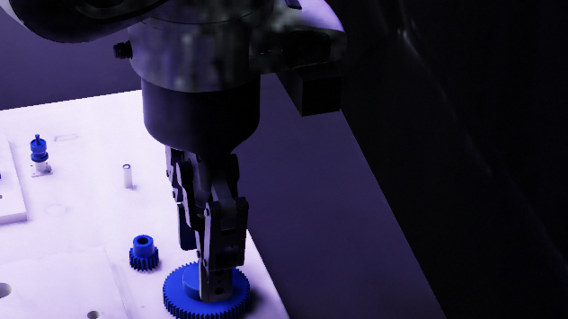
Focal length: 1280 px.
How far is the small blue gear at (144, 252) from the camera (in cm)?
95.1
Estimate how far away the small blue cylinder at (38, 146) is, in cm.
109.7
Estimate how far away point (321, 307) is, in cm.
92.0
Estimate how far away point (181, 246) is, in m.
0.917
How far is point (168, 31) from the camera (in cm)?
73.9
